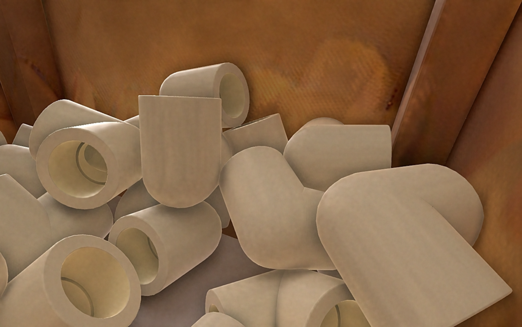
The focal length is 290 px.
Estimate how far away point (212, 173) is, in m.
0.120
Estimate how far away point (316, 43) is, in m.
0.147
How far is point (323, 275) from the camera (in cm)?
10.1
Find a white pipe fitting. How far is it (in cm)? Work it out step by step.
Location: (175, 125)
Edges: (183, 96), (189, 206)
Size in the image = √((189 - 183)² + (206 - 96)²) = 110 px
Physical size ≈ 4.4 cm
Distance = focal length · physical size / size in the image = 290 · 4.4 / 110 = 11.6 cm
